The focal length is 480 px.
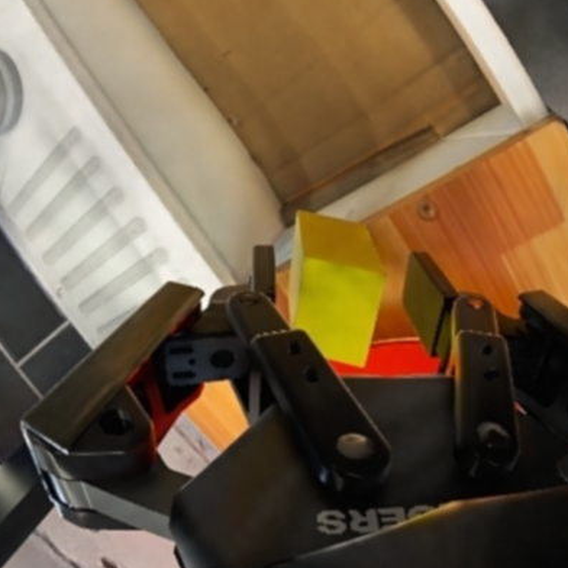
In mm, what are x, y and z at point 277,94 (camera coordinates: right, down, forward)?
(-3, -112, 266)

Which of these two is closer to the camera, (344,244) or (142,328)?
(142,328)

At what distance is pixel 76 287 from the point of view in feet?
0.849

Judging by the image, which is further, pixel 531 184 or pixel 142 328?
pixel 531 184

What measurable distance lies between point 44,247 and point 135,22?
14.9 cm

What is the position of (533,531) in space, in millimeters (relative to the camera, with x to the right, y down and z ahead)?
(24, 24, 37)

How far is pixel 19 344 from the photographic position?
24.2 centimetres

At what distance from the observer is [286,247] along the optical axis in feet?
0.828

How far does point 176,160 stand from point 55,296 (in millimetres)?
117

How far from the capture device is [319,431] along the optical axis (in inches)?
3.02

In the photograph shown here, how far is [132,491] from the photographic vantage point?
7.5cm

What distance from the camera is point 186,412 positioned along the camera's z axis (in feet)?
0.923

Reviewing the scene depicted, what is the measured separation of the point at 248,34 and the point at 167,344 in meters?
0.210

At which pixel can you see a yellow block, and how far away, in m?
[333,297], 0.161 m

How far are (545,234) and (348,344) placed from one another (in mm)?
86

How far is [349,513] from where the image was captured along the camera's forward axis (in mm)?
68

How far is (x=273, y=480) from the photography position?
2.92 inches

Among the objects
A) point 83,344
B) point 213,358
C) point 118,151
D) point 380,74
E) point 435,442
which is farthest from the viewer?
point 83,344
